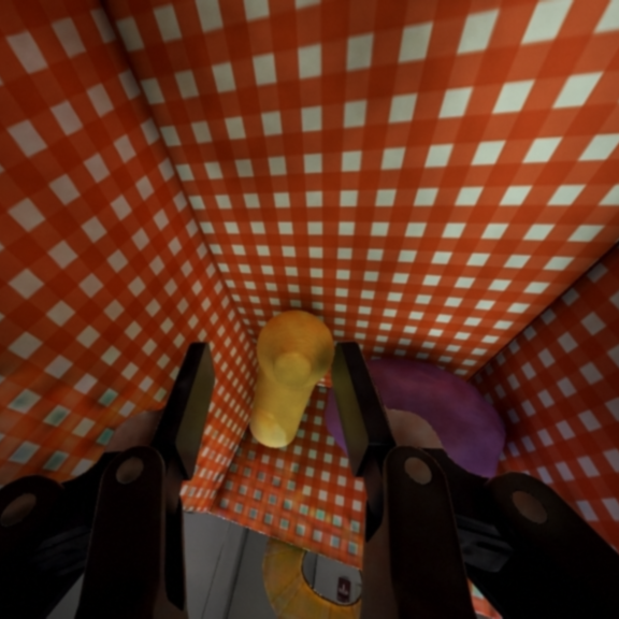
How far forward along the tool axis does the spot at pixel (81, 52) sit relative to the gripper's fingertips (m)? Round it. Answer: 0.01 meters.
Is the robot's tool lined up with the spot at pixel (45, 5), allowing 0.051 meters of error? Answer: No.
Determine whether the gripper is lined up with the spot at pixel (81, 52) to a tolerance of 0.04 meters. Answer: No.
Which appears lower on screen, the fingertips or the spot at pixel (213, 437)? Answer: The spot at pixel (213, 437).
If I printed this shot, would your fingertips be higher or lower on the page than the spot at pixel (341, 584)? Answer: Higher.
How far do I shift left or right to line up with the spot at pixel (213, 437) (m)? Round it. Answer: Left by 0.04 meters.
